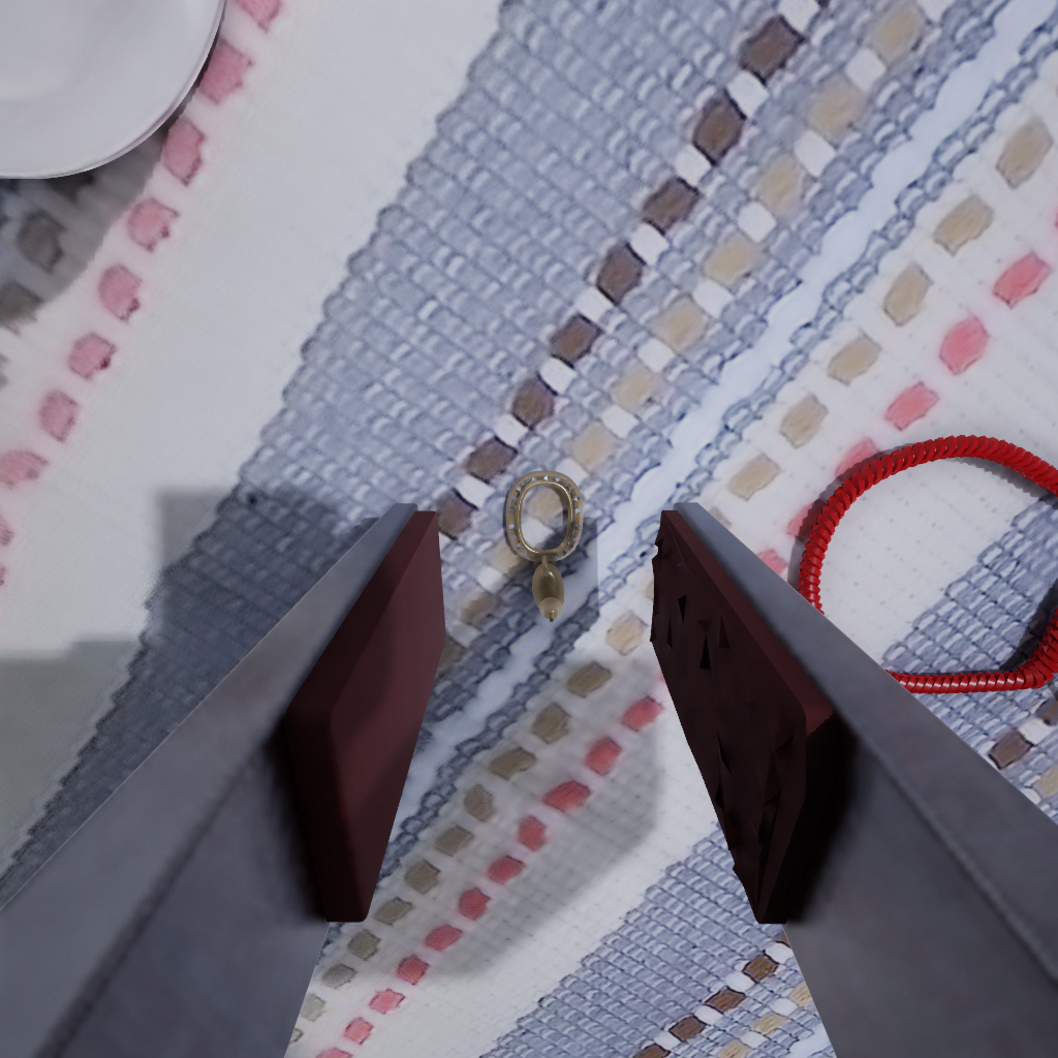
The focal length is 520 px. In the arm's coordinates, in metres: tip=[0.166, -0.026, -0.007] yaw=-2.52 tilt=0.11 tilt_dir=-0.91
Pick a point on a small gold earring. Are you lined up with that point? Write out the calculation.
Small gold earring: at (550, 603)
Going straight down, the gripper lands at: (543, 532)
Error right in the picture ≈ 0.001 m
Error up in the picture ≈ -0.013 m
Picture right, in the arm's axes = (cos(yaw), sin(yaw)) = (cos(-2.52), sin(-2.52)) = (-0.813, -0.582)
Picture up, in the arm's axes = (-sin(yaw), cos(yaw)) = (0.582, -0.813)
Move = error right · picture right + error up · picture up = 0.001 · (-0.813, -0.582) + (-0.013) · (0.582, -0.813) = (-0.008, 0.010) m
Goal = tip + move = (0.166, -0.026) + (-0.008, 0.010) = (0.158, -0.016) m
Length of the move = √((-0.008)² + 0.010²) = 0.013 m
Lined up (within 0.02 m)? 0.013 < 0.02, so yes
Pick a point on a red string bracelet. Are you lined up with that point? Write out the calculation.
Red string bracelet: at (1001, 449)
Going straight down, the gripper lands at: (543, 532)
Error right in the picture ≈ 0.080 m
Error up in the picture ≈ 0.016 m
Picture right, in the arm's axes = (cos(yaw), sin(yaw)) = (cos(-2.52), sin(-2.52)) = (-0.813, -0.582)
Picture up, in the arm's axes = (-sin(yaw), cos(yaw)) = (0.582, -0.813)
Move = error right · picture right + error up · picture up = 0.080 · (-0.813, -0.582) + 0.016 · (0.582, -0.813) = (-0.056, -0.060) m
Goal = tip + move = (0.166, -0.026) + (-0.056, -0.060) = (0.110, -0.086) m
Length of the move = √((-0.056)² + (-0.060)²) = 0.082 m
Lined up (within 0.02 m)? 0.082 ≥ 0.02, so no
